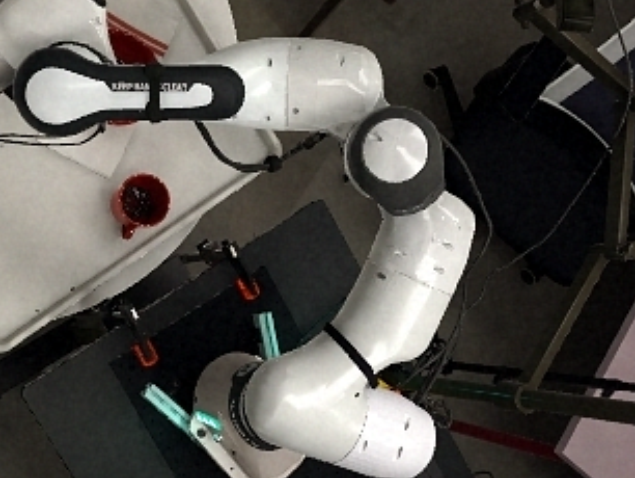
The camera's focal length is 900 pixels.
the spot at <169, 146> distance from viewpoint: 1.6 m
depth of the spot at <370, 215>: 2.6 m
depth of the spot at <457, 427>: 2.4 m
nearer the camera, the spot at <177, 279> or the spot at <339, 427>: the spot at <339, 427>
